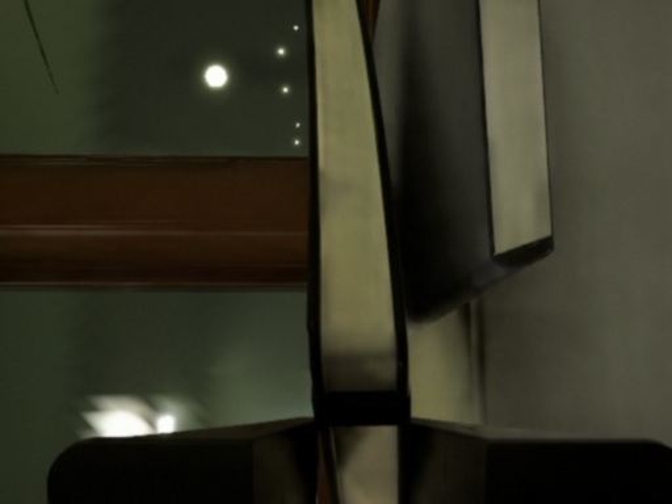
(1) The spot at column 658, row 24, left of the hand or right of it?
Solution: right
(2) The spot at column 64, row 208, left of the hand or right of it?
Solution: left
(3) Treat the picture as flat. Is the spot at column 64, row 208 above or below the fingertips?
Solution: above
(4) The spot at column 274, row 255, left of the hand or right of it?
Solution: left
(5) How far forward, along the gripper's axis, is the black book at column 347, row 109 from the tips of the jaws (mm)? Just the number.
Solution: 6
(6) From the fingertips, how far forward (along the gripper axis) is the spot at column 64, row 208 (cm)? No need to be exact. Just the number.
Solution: 13
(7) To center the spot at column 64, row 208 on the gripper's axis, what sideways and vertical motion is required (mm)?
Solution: left: 117, up: 39
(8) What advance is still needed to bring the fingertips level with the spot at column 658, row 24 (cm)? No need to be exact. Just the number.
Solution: 5
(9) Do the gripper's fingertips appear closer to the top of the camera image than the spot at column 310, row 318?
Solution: no
